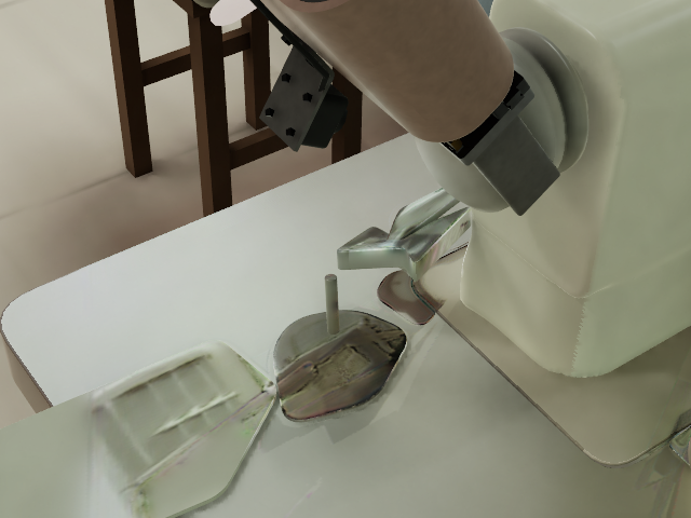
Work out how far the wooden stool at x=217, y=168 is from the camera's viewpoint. about 180.3 cm
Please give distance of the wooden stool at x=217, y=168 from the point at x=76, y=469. about 116.6 cm
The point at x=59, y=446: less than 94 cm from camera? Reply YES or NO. YES
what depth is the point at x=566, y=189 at about 63.0 cm
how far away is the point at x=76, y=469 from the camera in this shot about 66.2 cm
